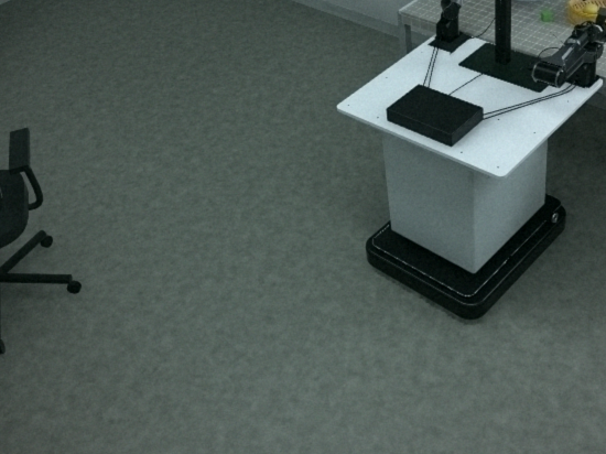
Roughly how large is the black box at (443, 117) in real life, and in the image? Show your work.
True span: about 28.9 cm
Opposite edges: (397, 99), (472, 129)
Apparent span = sqrt((472 - 397)^2 + (129 - 99)^2) = 81 px
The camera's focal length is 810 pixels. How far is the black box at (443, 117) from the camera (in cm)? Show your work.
Distance = focal length * true span / apparent span = 810 * 28.9 / 81 = 289.0 cm
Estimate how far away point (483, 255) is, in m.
3.011
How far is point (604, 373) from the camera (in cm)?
278.2
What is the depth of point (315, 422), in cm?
275.1
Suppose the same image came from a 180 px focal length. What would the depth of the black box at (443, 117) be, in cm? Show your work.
Distance = focal length * true span / apparent span = 180 * 28.9 / 81 = 64.2 cm
